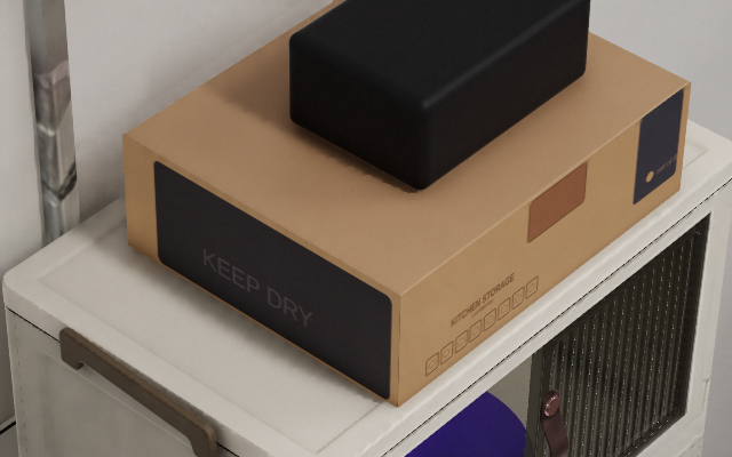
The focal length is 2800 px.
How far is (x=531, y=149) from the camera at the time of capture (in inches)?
73.97

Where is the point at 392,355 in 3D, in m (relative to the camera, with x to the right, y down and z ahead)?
(0.017, 0.082, 1.798)

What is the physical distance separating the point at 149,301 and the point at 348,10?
0.787 feet

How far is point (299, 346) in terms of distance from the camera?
1.866 metres

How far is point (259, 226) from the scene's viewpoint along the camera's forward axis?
183.0 cm

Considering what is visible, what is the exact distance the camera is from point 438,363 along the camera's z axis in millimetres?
1839

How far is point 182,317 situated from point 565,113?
0.969 feet

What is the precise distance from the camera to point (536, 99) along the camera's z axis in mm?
1898

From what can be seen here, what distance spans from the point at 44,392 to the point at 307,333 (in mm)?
214

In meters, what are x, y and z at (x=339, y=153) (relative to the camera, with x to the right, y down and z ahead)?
(-0.018, -0.050, 1.873)

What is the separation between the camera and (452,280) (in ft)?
5.917

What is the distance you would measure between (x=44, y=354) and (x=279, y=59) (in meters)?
0.262

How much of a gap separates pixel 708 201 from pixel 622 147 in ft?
0.494

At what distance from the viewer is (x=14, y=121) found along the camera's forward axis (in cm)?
189.3

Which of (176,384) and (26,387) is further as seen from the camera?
(26,387)

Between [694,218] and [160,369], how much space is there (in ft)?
1.397

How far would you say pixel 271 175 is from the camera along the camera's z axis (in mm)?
1854

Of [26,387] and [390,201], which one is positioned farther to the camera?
[26,387]

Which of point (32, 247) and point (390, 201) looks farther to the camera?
point (32, 247)

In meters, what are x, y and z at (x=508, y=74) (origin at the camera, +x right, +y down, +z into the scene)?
(0.094, -0.102, 1.854)

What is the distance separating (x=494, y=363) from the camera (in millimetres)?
1882
